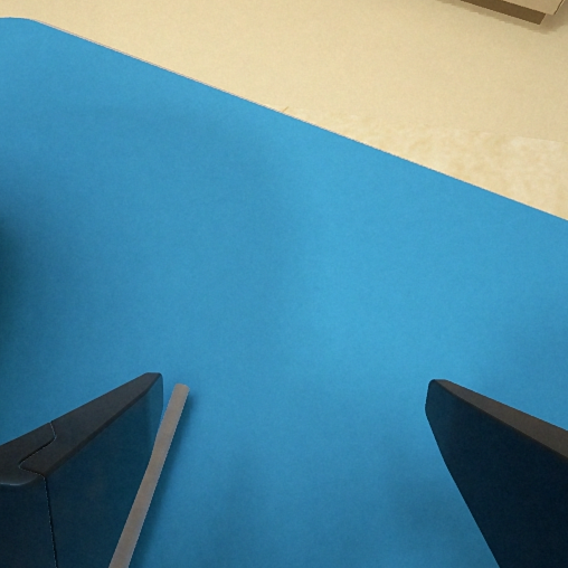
> Along the viewing direction, how far away is point (522,522)? Measure in cm.
Approx. 7.7 cm.
> Please determine how far apart point (539,423) and point (522,522) are. Measure in cm.
Approx. 1.9 cm.
> How far away from the viewer does point (567,452) sit? Measure in cm.
Approx. 7.1 cm.
> How far does point (526,545) sit from point (27,445)? Measure in cm.
Approx. 8.9 cm.
> Checking: how far is point (27,445) from my camera right now? Measure in cm.
Approx. 6.3 cm.
> Determine the additional camera distance of point (129,434) over point (53,546). Measure in cm.
Approx. 2.4 cm.
